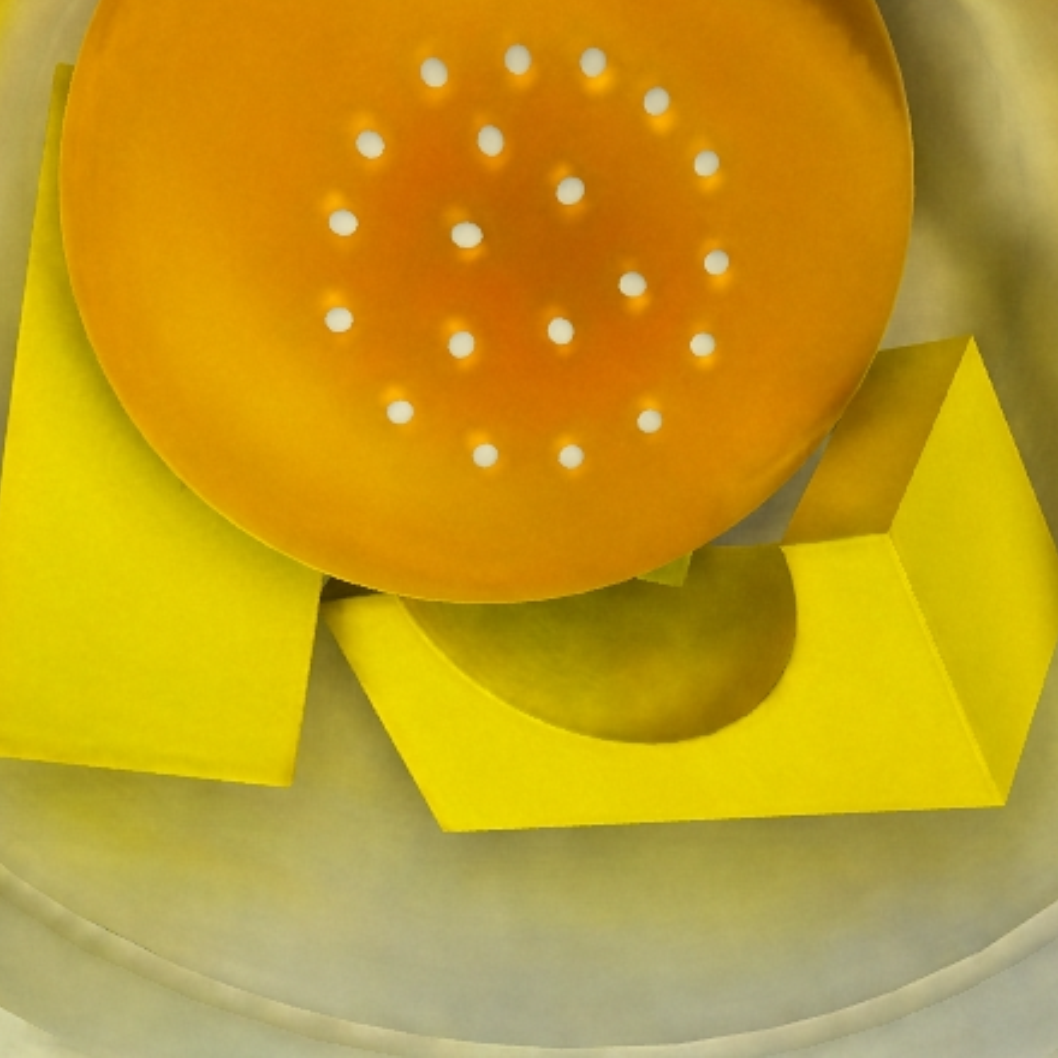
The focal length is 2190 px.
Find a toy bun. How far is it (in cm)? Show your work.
Position in the image: (419, 78)
Edge pixels: (60, 177), (913, 177)
Apparent span = 913 - 60 = 853 px
Actual span ≈ 7.2 cm
Distance from the camera = focal length × actual span / apparent span = 2190 × 7.2 / 853 = 18.5 cm
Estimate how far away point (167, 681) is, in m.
0.201
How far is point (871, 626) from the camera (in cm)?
18.1
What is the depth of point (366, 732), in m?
0.238
